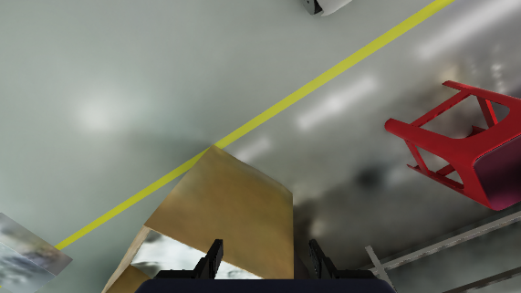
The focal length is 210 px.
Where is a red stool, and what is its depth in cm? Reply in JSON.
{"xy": [499, 177], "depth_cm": 67.3}
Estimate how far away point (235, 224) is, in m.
0.755
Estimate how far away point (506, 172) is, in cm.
66.5
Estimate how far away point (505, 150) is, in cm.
63.5
